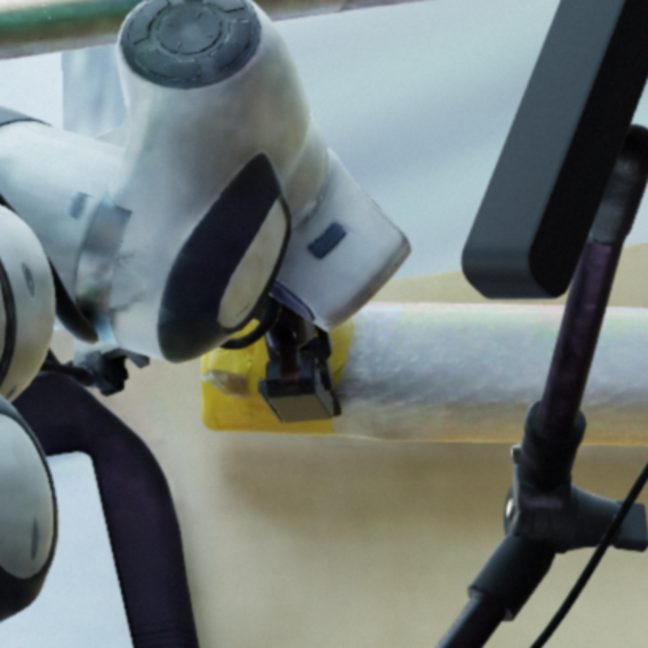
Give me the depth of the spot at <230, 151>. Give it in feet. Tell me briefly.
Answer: Estimated at 6.9 feet.
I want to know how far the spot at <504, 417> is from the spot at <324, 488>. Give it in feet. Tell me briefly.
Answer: Somewhere around 0.4 feet.
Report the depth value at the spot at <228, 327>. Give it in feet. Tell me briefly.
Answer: It's 6.9 feet away.
